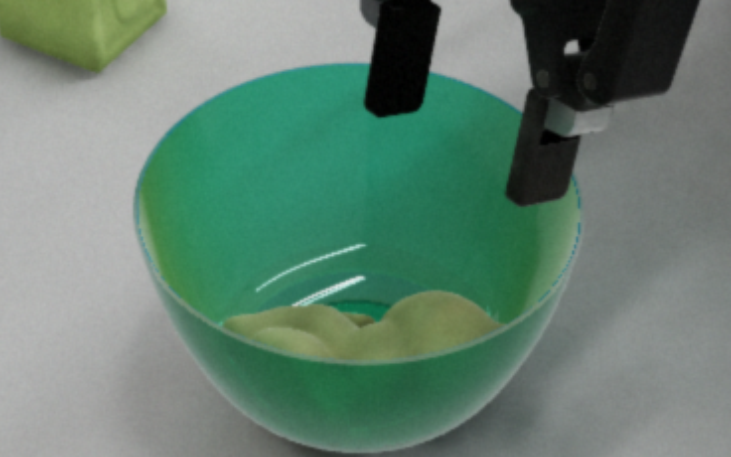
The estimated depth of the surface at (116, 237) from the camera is 685mm.
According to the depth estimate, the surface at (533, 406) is 621mm from the camera.
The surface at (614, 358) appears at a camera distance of 639mm.
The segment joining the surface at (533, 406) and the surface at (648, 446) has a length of 44mm.
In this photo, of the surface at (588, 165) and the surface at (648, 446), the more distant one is the surface at (588, 165).
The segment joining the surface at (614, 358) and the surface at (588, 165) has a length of 110mm.
